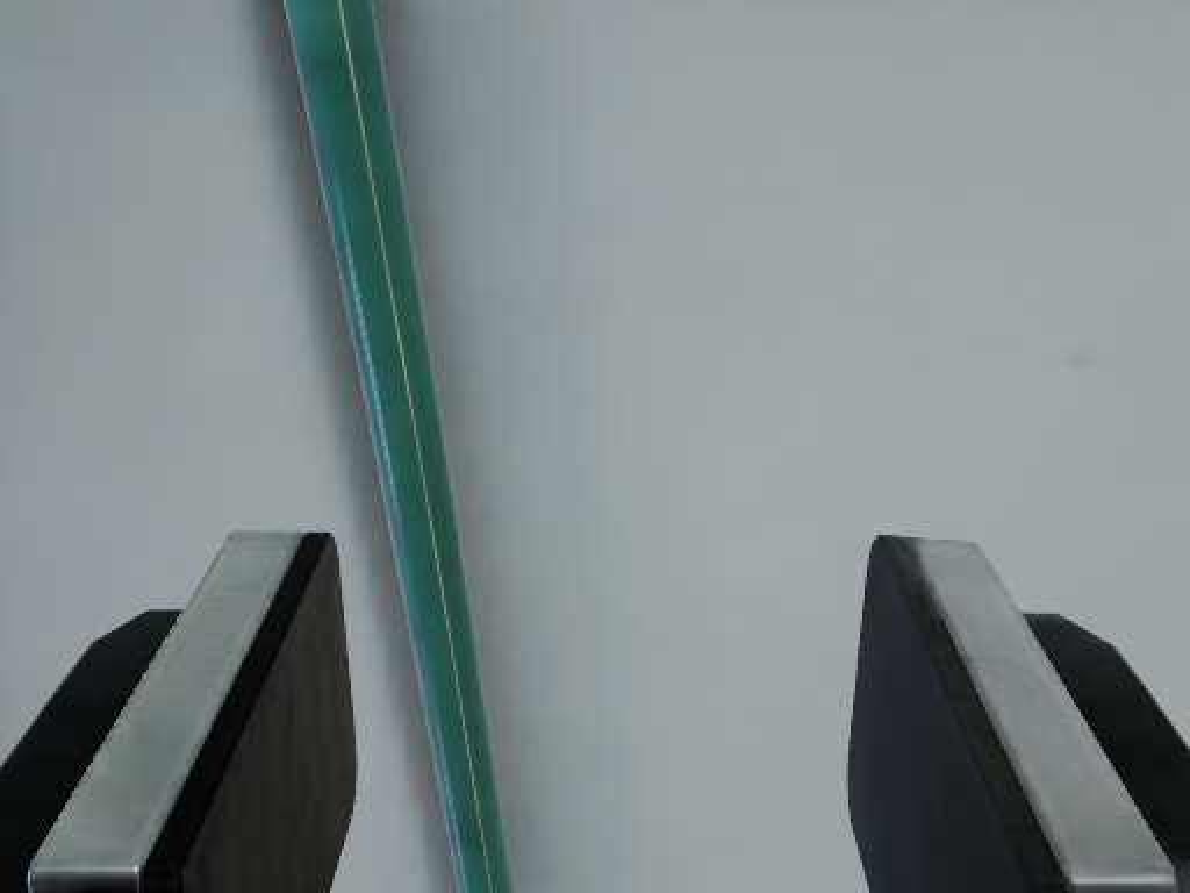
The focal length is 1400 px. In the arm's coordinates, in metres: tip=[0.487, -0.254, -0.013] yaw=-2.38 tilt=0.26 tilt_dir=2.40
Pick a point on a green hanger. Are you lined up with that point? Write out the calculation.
Green hanger: pixel (345, 133)
Spot straight below the gripper: (578, 154)
Gap right in the picture ≈ -0.024 m
Gap up in the picture ≈ 0.006 m
Picture right, in the arm's axes = (cos(yaw), sin(yaw)) = (cos(-2.38), sin(-2.38)) = (-0.724, -0.690)
Picture up, in the arm's axes = (-sin(yaw), cos(yaw)) = (0.690, -0.724)
Move = gap right · picture right + gap up · picture up = -0.024 · (-0.724, -0.690) + 0.006 · (0.690, -0.724) = (0.022, 0.012) m
Goal = tip + move = (0.487, -0.254) + (0.022, 0.012) = (0.509, -0.242) m
Distance to move = √(0.022² + 0.012²) = 0.025 m
Lined up (within 0.02 m)? 0.025 ≥ 0.02, so no
